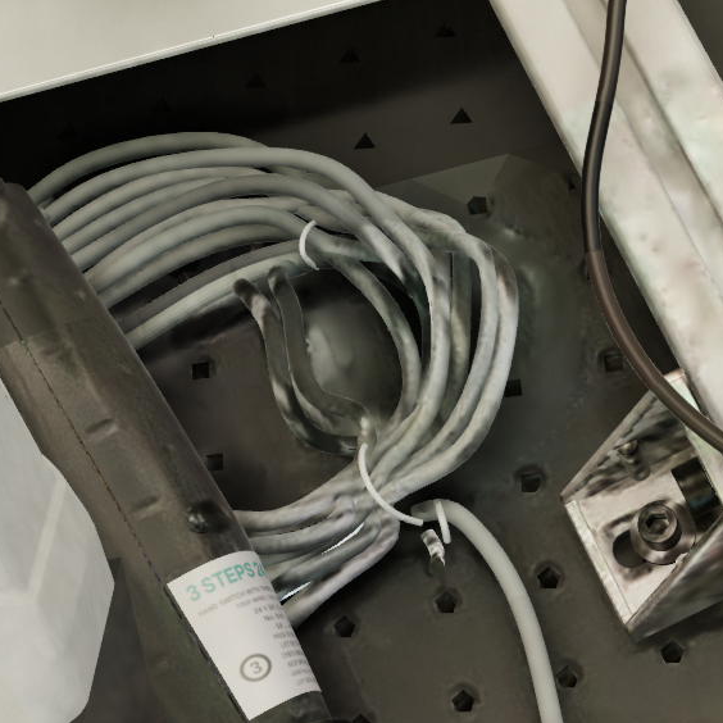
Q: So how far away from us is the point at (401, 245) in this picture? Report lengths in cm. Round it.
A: ~100 cm.
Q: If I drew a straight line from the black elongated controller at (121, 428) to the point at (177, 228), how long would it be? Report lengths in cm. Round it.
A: ~8 cm.
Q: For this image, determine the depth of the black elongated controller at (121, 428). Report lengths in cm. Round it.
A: ~97 cm.
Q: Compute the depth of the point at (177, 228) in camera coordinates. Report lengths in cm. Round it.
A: ~103 cm.
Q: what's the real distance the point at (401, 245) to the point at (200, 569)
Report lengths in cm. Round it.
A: ~10 cm.
